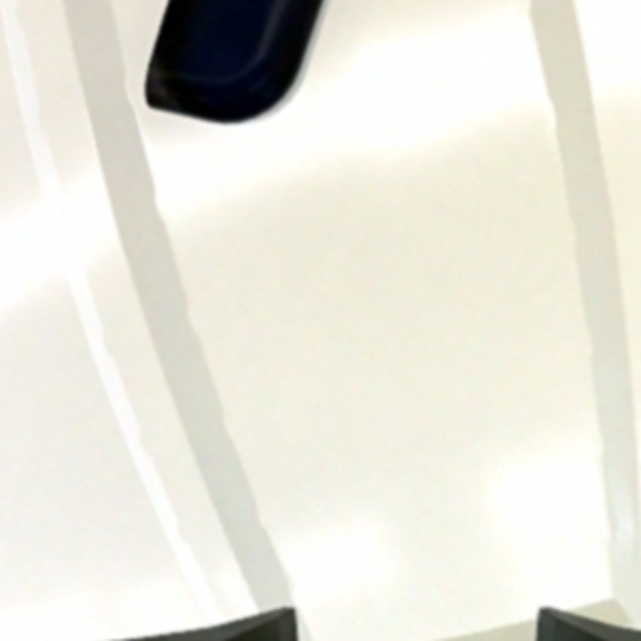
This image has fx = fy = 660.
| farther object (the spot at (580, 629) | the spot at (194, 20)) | The spot at (194, 20) |
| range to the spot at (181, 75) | 127 mm |
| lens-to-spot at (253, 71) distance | 126 mm |
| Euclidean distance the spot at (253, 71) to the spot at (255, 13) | 12 mm |
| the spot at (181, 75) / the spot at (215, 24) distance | 12 mm |
